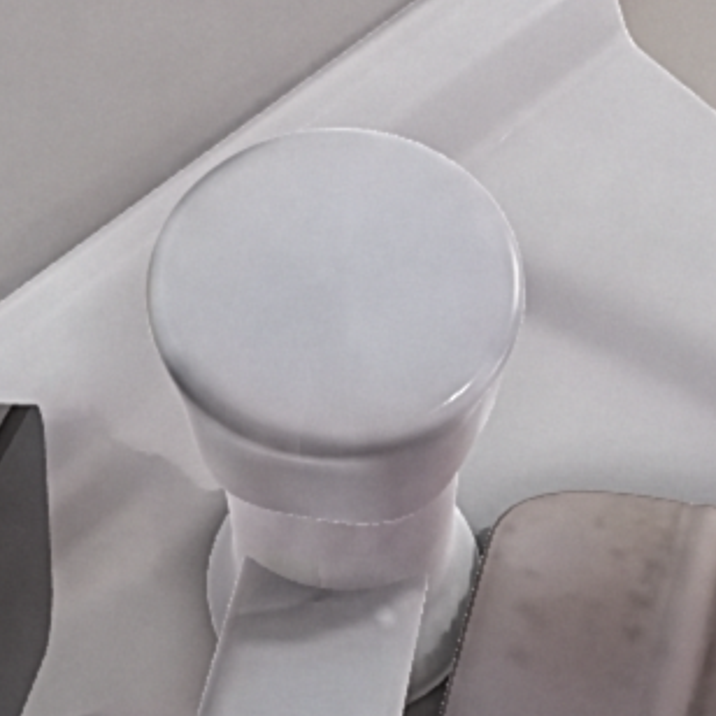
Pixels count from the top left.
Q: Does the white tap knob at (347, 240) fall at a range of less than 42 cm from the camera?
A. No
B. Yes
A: B.
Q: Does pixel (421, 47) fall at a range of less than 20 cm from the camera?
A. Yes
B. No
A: B.
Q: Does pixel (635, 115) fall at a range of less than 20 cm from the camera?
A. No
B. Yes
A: A.
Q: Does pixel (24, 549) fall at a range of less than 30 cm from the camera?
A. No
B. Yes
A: B.
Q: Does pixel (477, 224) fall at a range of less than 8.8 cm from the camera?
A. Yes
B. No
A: B.
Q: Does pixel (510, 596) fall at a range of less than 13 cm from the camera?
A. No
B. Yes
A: A.
